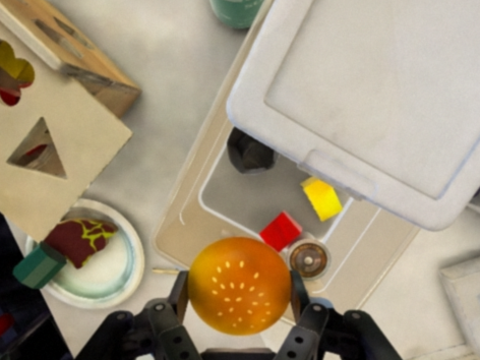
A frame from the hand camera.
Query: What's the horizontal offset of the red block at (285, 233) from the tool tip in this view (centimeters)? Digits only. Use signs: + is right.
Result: 5.1
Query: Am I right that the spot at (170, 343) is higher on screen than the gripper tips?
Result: no
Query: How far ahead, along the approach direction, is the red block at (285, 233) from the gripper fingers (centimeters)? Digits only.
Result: 12.0
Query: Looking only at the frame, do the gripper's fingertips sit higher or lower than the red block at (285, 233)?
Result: lower
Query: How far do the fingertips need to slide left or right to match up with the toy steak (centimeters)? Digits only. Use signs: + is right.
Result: -21.2
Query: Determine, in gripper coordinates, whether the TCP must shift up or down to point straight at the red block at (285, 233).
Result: down
